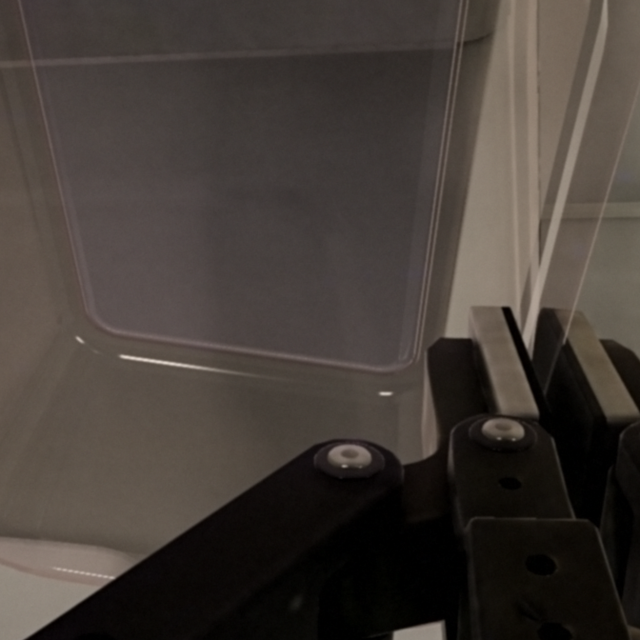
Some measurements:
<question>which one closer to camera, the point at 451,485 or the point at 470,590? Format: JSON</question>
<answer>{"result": "point at 470,590"}</answer>
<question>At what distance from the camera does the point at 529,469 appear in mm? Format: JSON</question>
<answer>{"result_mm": 117}</answer>
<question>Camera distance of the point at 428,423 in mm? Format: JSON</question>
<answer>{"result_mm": 150}</answer>
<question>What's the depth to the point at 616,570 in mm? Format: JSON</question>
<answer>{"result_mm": 128}</answer>
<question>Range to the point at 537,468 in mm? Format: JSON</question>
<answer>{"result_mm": 117}</answer>
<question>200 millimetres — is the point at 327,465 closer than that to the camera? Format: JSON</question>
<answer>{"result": true}</answer>
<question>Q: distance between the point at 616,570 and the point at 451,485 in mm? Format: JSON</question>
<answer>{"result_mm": 25}</answer>
